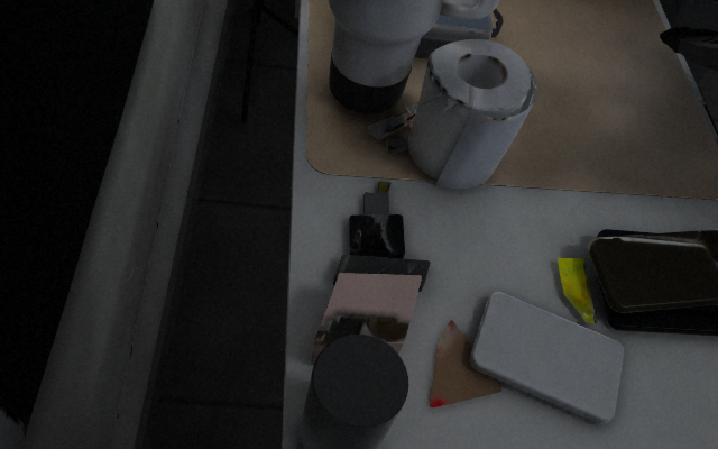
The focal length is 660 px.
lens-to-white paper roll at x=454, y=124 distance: 55.0 cm
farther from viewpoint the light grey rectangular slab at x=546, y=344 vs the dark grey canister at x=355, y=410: The light grey rectangular slab
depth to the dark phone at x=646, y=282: 55.1 cm
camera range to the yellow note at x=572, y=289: 56.3 cm
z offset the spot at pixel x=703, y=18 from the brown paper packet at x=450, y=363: 43.4 cm
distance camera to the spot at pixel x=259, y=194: 149.1 cm
